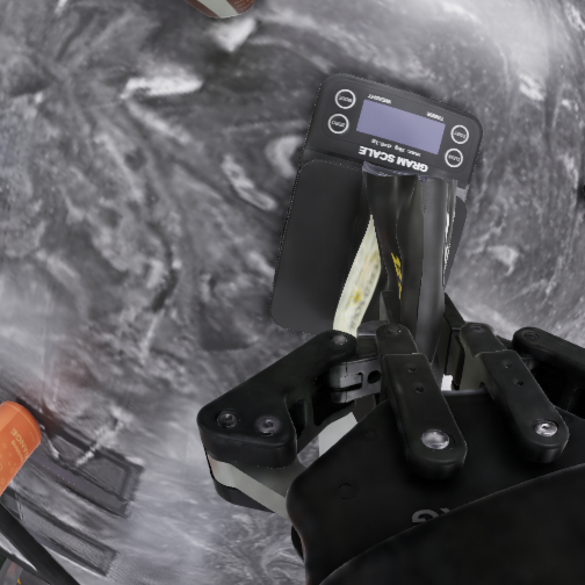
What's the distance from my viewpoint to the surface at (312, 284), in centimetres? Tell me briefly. The camera is separated from the surface at (312, 284) by 27.2 centimetres.
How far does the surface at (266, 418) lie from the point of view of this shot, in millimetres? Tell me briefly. The depth of the surface at (266, 418) is 82 millimetres.
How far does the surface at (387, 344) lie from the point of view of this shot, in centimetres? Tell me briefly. From the viewpoint of this photo, the surface at (387, 344) is 11.0 centimetres away.
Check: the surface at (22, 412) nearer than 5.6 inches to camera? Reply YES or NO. NO.
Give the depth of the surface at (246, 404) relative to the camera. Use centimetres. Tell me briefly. From where the picture was taken, the surface at (246, 404) is about 8.8 centimetres away.
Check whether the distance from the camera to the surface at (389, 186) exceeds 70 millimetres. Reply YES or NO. YES.
